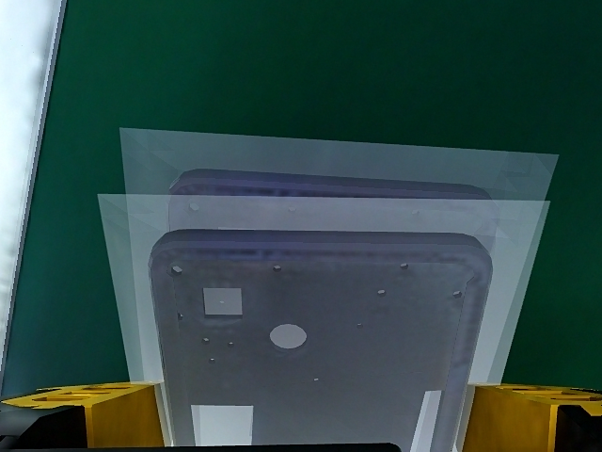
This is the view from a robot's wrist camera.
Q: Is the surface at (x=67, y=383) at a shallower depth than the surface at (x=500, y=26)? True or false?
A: false
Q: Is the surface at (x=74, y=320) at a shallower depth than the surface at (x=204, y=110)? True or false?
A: false
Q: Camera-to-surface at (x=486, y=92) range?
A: 129 mm
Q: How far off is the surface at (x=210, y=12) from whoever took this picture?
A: 120 mm
